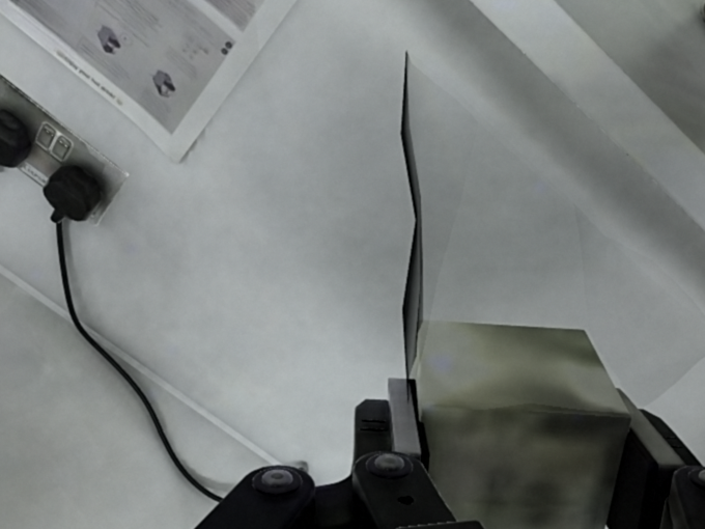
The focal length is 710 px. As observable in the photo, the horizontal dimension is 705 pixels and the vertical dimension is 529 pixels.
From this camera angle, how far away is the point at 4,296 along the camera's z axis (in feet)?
2.604

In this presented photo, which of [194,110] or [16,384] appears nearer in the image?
[194,110]

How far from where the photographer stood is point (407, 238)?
24.82 inches

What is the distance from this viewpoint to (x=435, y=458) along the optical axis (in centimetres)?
13.8

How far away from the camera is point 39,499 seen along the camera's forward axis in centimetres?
69.6

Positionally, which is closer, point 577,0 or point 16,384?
point 577,0

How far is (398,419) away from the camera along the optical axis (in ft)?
0.446

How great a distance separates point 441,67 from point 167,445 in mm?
533

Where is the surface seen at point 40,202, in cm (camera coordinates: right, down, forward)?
(-32.4, -6.4, 72.8)

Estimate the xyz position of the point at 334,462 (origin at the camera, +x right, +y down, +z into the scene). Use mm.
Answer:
(-23, 246, 862)

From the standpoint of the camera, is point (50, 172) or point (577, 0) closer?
point (577, 0)

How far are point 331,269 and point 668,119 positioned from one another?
1.476 feet

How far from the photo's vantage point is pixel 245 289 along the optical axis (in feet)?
2.374

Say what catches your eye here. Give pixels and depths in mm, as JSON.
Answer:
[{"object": "container", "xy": [585, 355], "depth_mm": 129}]

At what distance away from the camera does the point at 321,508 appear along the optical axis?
0.366ft

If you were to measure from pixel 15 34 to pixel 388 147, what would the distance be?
337 millimetres

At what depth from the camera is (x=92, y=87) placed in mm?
624

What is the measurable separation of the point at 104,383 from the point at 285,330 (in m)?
0.240
